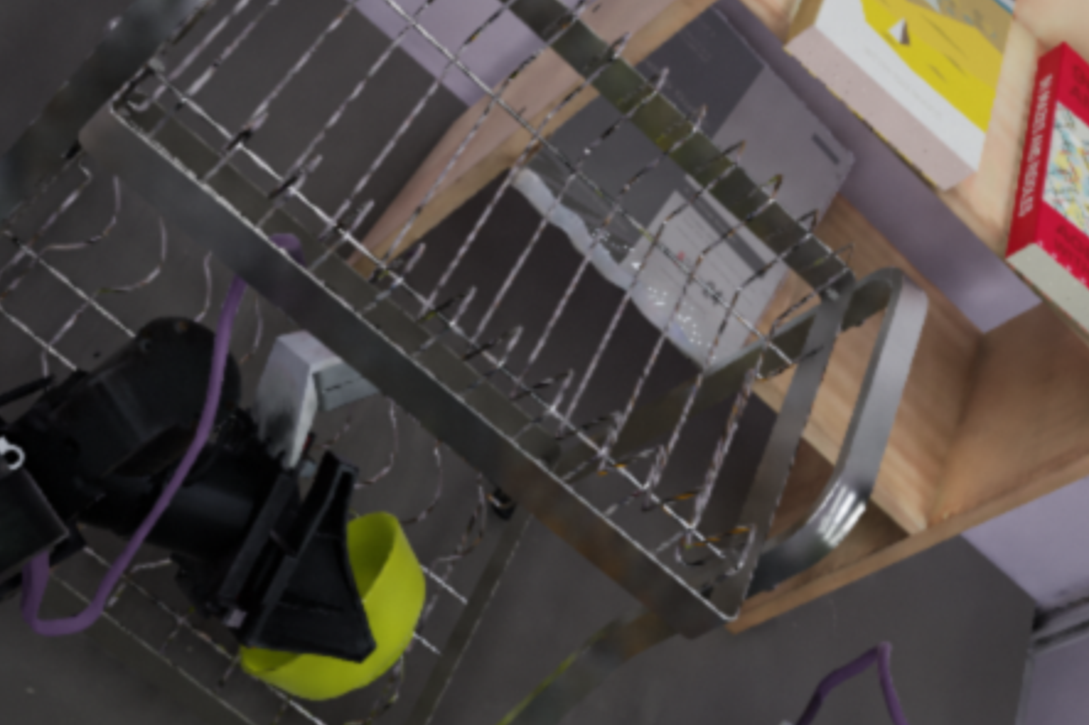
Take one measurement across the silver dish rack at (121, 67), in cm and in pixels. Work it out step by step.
Real size ≈ 37.7 cm
Opposite edges: (86, 61), (688, 638)
Size in the image = √((688 − 86)² + (638 − 61)²) = 834 px
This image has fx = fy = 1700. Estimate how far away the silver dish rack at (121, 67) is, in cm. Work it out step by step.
Depth = focal length × real size / size in the image = 1700 × 37.7 / 834 = 76.8 cm
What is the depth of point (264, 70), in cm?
123.6
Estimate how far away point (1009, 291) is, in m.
1.353
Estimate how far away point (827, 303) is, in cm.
97.6
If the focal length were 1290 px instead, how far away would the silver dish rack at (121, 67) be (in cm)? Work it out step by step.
Depth = focal length × real size / size in the image = 1290 × 37.7 / 834 = 58.3 cm
